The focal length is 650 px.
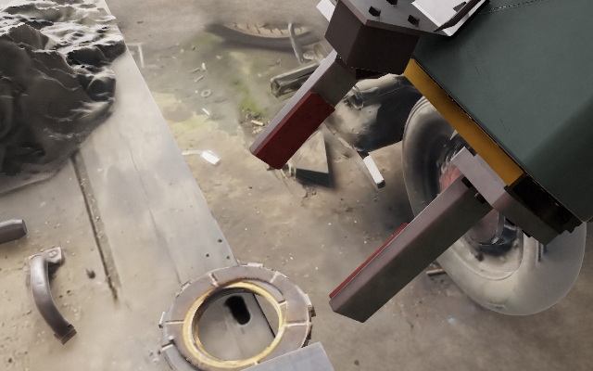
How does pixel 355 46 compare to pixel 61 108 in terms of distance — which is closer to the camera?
pixel 355 46

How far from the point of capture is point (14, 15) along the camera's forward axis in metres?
0.753

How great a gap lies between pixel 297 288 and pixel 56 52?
33.5 cm

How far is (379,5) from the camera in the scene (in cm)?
22.4

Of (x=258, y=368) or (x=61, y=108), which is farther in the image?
(x=61, y=108)

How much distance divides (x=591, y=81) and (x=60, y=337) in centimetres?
37.4

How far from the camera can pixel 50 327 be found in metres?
0.439

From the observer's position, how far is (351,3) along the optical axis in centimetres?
21.4

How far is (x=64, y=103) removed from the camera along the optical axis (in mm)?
622

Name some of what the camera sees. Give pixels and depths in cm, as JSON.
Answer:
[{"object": "grey metal pull handle", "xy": [35, 269], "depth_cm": 46.4}]

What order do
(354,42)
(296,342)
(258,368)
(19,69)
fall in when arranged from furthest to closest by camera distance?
(19,69)
(296,342)
(258,368)
(354,42)

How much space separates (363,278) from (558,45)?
0.323 ft

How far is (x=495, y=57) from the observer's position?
0.210 meters

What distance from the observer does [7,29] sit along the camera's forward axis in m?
0.579

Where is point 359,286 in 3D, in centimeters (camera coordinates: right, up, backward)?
(2.2, -3.5, -22.9)

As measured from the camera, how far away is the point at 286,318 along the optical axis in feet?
1.403

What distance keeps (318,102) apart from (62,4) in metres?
0.618

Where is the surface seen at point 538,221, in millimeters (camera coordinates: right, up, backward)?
(76, -11, -205)
